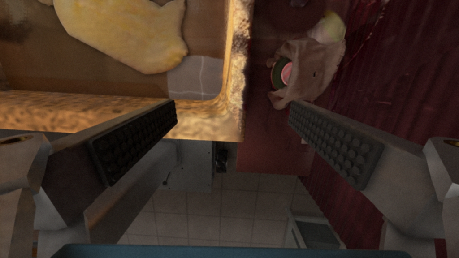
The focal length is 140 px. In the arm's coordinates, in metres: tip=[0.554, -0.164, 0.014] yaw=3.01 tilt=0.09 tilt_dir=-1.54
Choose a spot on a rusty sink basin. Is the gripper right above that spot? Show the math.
Rusty sink basin: at (231, 125)
Spot straight below the gripper: (233, 97)
Offset right in the image ≈ -0.003 m
Offset up in the image ≈ -0.046 m
Image right, in the arm's axes = (cos(yaw), sin(yaw)) = (cos(3.01), sin(3.01)) = (-0.991, 0.131)
Image up, in the arm's axes = (-sin(yaw), cos(yaw)) = (-0.131, -0.991)
Move = offset right × image right + offset up × image up = -0.003 × (-0.991, 0.131) + (-0.046) × (-0.131, -0.991) = (0.009, 0.045) m
New position = tip + move = (0.554, -0.164) + (0.009, 0.045) = (0.563, -0.119) m
Distance to move = √(0.009² + 0.045²) = 0.046 m
Lined up (within 0.02 m)? 0.046 ≥ 0.02, so no
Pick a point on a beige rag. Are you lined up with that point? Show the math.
Beige rag: at (320, 56)
Spot straight below the gripper: (233, 97)
Offset right in the image ≈ 0.183 m
Offset up in the image ≈ 0.079 m
Image right, in the arm's axes = (cos(yaw), sin(yaw)) = (cos(3.01), sin(3.01)) = (-0.991, 0.131)
Image up, in the arm's axes = (-sin(yaw), cos(yaw)) = (-0.131, -0.991)
Move = offset right × image right + offset up × image up = 0.183 × (-0.991, 0.131) + 0.079 × (-0.131, -0.991) = (-0.192, -0.054) m
New position = tip + move = (0.554, -0.164) + (-0.192, -0.054) = (0.362, -0.218) m
Distance to move = √((-0.192)² + (-0.054)²) = 0.199 m
Lined up (within 0.02 m)? 0.199 ≥ 0.02, so no
